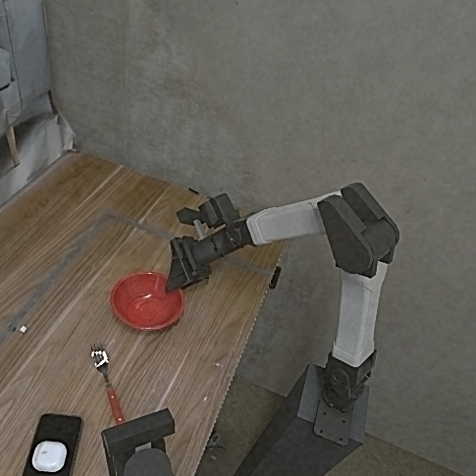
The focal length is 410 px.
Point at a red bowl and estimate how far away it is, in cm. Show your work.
Position in the image: (144, 294)
Endpoints: (115, 284), (179, 316)
Apparent span = √((179 - 115)² + (316 - 284)²) = 72 px
Actual span ≈ 16.2 cm
Depth = focal length × actual span / apparent span = 410 × 16.2 / 72 = 92.2 cm
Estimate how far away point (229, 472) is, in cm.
161.3
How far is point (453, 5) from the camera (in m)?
0.766
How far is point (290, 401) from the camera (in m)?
0.982
